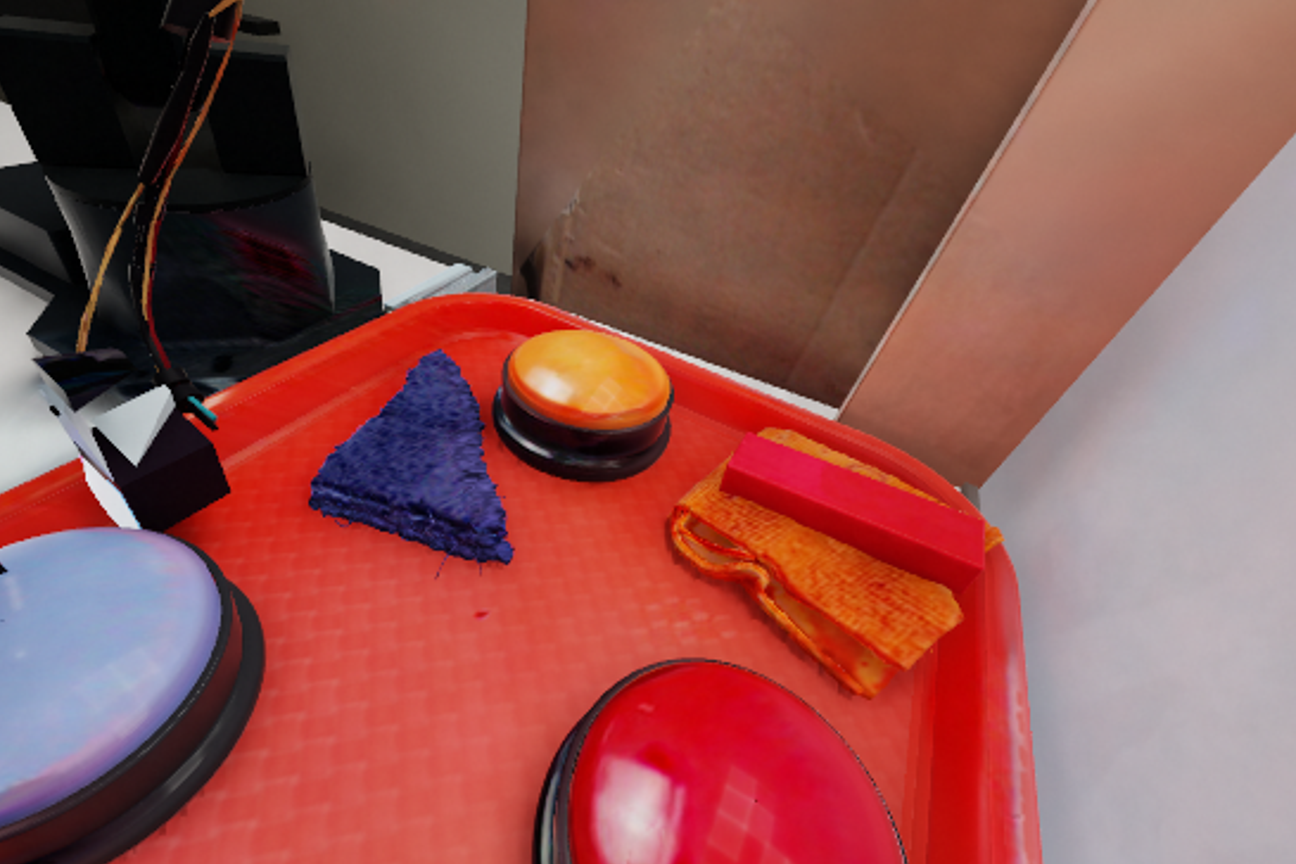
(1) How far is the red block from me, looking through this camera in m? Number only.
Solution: 0.177
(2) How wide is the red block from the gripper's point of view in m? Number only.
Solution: 0.026
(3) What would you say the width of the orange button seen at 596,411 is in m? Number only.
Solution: 0.078
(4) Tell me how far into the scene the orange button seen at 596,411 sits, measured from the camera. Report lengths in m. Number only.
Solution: 0.214
